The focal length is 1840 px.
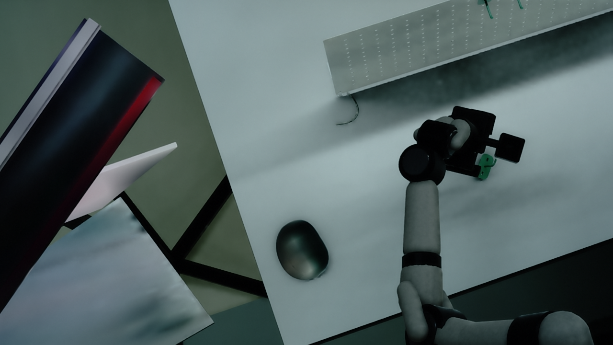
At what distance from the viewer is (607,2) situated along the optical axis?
3.228 m

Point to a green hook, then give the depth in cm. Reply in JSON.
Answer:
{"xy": [485, 166], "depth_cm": 323.1}

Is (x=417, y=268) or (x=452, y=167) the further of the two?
(x=452, y=167)

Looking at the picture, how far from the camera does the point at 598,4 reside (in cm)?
322.5

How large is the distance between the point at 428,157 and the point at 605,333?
91.6cm

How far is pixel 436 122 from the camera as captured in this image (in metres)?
3.019

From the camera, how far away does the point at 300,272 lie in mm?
3211

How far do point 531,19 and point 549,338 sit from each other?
729 millimetres

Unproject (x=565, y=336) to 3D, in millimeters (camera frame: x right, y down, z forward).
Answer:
(373, 236, 2652)

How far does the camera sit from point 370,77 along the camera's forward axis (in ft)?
10.612

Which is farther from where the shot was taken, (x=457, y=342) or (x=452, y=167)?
(x=452, y=167)

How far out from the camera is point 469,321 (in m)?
2.834

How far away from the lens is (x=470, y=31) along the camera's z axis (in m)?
3.142

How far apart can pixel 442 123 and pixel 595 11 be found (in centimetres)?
43.4

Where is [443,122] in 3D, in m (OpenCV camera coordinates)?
(0.225, -0.081, 3.020)

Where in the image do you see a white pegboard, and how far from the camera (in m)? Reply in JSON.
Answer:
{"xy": [339, 76], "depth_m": 3.162}

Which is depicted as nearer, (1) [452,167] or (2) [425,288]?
(2) [425,288]

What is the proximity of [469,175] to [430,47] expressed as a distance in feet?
0.758

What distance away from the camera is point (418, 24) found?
3000 millimetres
